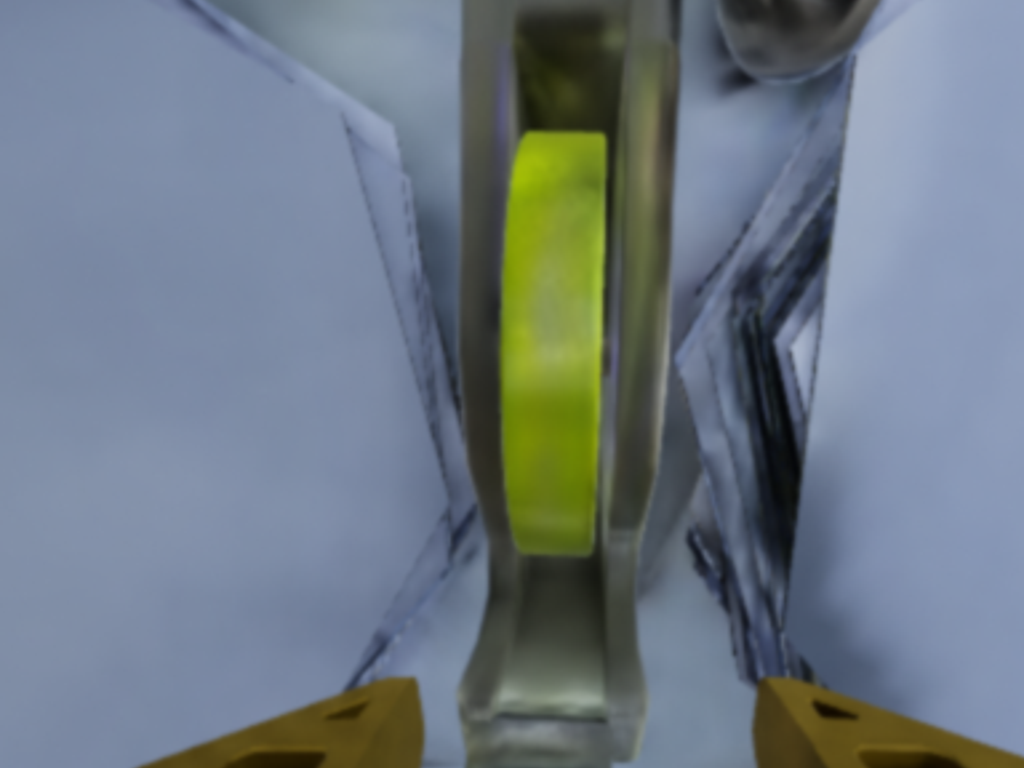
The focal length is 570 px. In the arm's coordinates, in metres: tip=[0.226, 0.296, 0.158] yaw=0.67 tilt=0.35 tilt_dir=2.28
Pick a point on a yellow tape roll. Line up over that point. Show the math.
Yellow tape roll: at (550, 377)
Going straight down, the gripper lands at: (588, 553)
Error right in the image ≈ -0.008 m
Error up in the image ≈ 0.052 m
Image right, in the arm's axes = (cos(yaw), sin(yaw)) = (cos(0.67), sin(0.67)) = (0.784, 0.621)
Image up, in the arm's axes = (-sin(yaw), cos(yaw)) = (-0.621, 0.784)
Move = error right * image right + error up * image up = -0.008 * (0.784, 0.621) + 0.052 * (-0.621, 0.784) = (-0.039, 0.036) m
Goal = tip + move = (0.226, 0.296) + (-0.039, 0.036) = (0.187, 0.332) m
Distance to move = sqrt((-0.039)^2 + 0.036^2) = 0.053 m
Already lined up (within 0.02 m)? 0.053 >= 0.02, so no
